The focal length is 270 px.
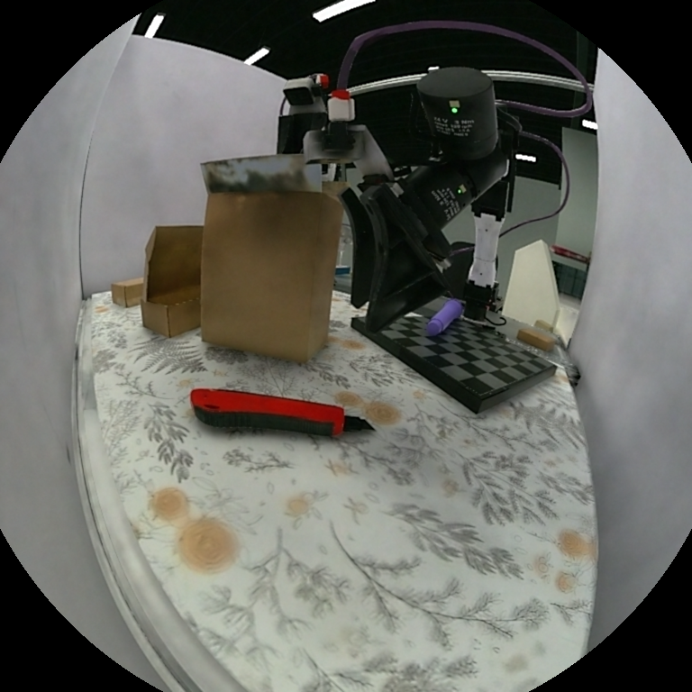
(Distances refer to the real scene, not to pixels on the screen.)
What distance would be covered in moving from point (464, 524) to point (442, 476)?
0.162 feet

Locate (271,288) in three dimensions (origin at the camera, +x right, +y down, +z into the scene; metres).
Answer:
(-0.093, -0.072, 0.323)

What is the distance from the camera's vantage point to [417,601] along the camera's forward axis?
0.315 ft

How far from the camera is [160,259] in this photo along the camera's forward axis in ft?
1.218

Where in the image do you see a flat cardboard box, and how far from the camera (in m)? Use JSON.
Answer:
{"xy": [522, 333], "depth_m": 0.643}

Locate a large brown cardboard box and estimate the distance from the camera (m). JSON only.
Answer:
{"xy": [262, 201], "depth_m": 0.286}

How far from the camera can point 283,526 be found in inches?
5.42

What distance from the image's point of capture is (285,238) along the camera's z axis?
0.299 metres

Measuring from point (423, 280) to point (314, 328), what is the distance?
0.180 m

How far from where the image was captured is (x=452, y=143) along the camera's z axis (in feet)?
0.506

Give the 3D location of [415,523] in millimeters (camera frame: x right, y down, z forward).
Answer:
(47, 119, 150)

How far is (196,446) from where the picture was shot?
18.5 centimetres

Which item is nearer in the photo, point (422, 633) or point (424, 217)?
point (422, 633)

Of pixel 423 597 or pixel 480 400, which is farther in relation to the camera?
pixel 480 400

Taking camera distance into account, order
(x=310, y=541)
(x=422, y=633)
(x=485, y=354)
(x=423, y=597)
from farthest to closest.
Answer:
(x=485, y=354) → (x=310, y=541) → (x=423, y=597) → (x=422, y=633)

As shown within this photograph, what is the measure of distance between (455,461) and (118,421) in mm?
311

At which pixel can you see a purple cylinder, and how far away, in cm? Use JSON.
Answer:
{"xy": [433, 327], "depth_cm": 46.0}

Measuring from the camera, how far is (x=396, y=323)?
20.21 inches

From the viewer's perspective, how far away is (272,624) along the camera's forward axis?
77mm

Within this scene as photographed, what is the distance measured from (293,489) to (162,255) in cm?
42.9
